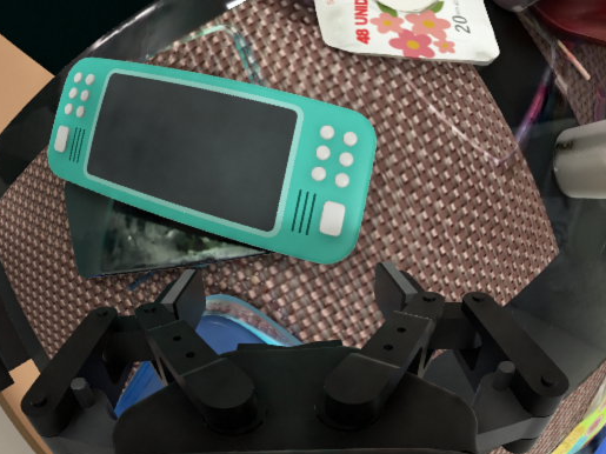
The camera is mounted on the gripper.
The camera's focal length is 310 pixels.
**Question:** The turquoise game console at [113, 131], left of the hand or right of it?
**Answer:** left

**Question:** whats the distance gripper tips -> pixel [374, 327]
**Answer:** 8.5 cm

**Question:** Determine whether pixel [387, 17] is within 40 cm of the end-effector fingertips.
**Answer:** yes

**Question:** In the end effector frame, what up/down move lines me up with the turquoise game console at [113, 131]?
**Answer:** 7.9 cm up

